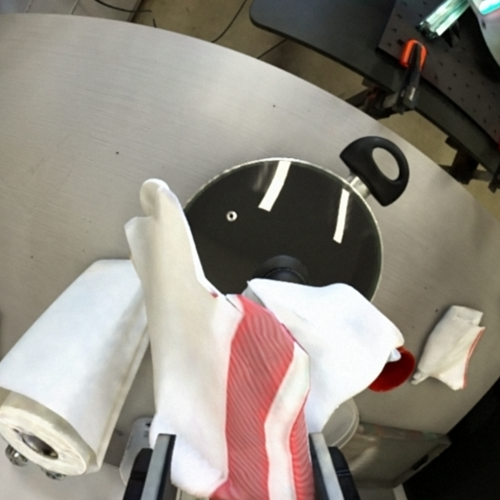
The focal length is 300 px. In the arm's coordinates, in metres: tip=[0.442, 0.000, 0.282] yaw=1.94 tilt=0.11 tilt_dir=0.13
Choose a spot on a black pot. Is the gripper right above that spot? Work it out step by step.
Black pot: pixel (363, 157)
Going straight down, the gripper lands at: (238, 254)
Gap right in the image ≈ 0.126 m
Gap up in the image ≈ 0.101 m
Image right, in the arm's axes = (cos(yaw), sin(yaw)) = (cos(1.94), sin(1.94)) = (-0.361, 0.933)
Image up, in the arm's axes = (-sin(yaw), cos(yaw)) = (-0.933, -0.361)
Move = gap right × image right + gap up × image up = 0.126 × (-0.361, 0.933) + 0.101 × (-0.933, -0.361) = (-0.140, 0.081) m
New position = tip + move = (0.442, 0.000) + (-0.140, 0.081) = (0.302, 0.081) m
Length of the move = √((-0.140)² + 0.081²) = 0.162 m
Lined up (within 0.02 m)? 0.162 ≥ 0.02, so no
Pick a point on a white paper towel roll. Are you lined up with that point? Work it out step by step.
White paper towel roll: pixel (78, 392)
Going straight down, the gripper lands at: (238, 254)
Gap right in the image ≈ -0.132 m
Gap up in the image ≈ -0.074 m
Image right, in the arm's axes = (cos(yaw), sin(yaw)) = (cos(1.94), sin(1.94)) = (-0.361, 0.933)
Image up, in the arm's axes = (-sin(yaw), cos(yaw)) = (-0.933, -0.361)
Move = gap right × image right + gap up × image up = -0.132 × (-0.361, 0.933) + (-0.074) × (-0.933, -0.361) = (0.117, -0.096) m
New position = tip + move = (0.442, 0.000) + (0.117, -0.096) = (0.559, -0.096) m
Length of the move = √(0.117² + (-0.096)²) = 0.151 m
Lined up (within 0.02 m)? 0.151 ≥ 0.02, so no
